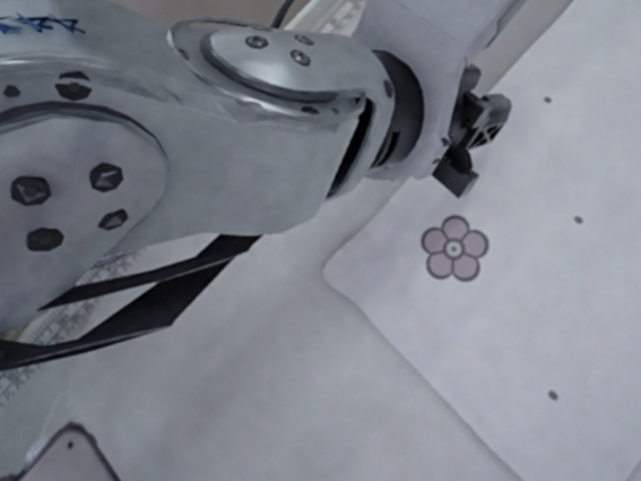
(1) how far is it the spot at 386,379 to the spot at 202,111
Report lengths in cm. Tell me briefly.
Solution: Roughly 22.5 cm in a straight line.
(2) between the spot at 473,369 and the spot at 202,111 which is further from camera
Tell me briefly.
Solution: That's the spot at 473,369.
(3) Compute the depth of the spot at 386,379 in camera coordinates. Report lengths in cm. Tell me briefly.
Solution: Approximately 28.1 cm.
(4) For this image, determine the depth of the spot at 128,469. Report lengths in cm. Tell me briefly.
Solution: It's roughly 33.0 cm from the lens.
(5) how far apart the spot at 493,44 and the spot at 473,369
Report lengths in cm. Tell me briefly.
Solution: Straight line: 22.4 cm.
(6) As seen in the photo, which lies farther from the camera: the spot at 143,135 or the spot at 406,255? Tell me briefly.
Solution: Farther: the spot at 406,255
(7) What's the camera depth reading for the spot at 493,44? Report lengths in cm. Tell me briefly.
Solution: Around 29.3 cm.
